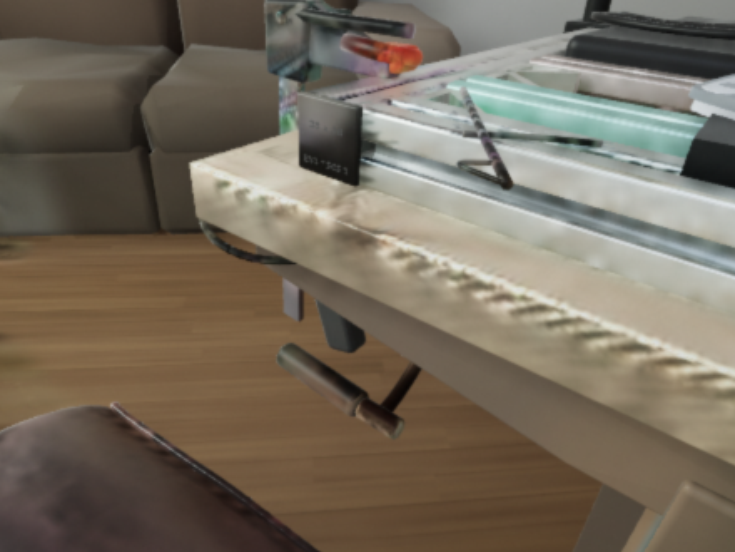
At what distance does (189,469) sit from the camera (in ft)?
0.724

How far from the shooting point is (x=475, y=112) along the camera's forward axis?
217 mm

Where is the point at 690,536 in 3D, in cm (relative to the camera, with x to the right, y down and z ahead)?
(12.3, 9.9, 19.6)

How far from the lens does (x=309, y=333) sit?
1323 mm

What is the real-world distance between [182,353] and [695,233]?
1216 mm

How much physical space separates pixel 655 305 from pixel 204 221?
224 millimetres

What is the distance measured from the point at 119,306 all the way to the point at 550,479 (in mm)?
1127

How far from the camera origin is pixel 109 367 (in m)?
1.187

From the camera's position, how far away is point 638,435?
19.8 centimetres

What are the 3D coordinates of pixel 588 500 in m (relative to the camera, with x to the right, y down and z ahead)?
(0.408, 0.415, 0.953)

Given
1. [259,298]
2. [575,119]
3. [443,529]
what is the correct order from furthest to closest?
1. [259,298]
2. [443,529]
3. [575,119]

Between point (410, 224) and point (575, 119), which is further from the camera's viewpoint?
point (575, 119)

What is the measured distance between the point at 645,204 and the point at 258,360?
1134 millimetres

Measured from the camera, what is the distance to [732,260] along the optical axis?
7.02 inches

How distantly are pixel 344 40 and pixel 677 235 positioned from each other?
0.644 ft

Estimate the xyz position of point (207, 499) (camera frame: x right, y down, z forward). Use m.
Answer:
(-0.062, 0.087, 0.202)

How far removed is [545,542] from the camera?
2.891ft

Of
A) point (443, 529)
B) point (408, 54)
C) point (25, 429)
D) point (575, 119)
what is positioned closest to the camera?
point (25, 429)

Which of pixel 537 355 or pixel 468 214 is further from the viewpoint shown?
pixel 468 214

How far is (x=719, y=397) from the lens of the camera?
154 mm

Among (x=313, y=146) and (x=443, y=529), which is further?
(x=443, y=529)

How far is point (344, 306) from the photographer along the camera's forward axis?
0.900ft

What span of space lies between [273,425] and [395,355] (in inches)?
13.76
